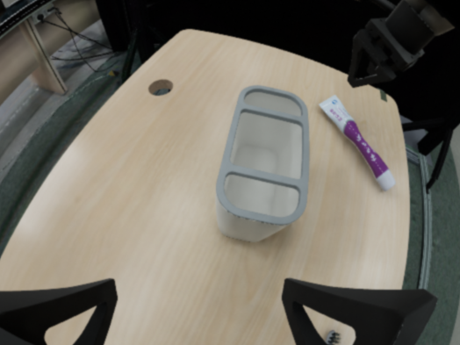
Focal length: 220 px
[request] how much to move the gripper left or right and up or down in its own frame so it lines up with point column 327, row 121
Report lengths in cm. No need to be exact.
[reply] 23 to the right, 13 up
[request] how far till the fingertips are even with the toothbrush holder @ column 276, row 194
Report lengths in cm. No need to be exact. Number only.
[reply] 17
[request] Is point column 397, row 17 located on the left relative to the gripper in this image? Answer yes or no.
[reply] No.
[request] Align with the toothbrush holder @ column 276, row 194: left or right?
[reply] right
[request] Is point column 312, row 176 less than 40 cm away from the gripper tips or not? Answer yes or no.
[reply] Yes.
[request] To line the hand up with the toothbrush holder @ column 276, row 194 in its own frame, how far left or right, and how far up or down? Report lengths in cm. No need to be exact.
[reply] 10 to the right, 2 up
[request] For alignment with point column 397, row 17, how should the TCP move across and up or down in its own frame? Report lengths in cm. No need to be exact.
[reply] 22 to the right, 23 up
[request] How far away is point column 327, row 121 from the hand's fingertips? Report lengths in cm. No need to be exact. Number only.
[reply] 37
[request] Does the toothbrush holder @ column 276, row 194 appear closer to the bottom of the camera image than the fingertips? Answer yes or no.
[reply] No.
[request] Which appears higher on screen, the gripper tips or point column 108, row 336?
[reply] The gripper tips.
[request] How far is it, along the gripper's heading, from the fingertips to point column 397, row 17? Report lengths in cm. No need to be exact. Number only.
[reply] 4
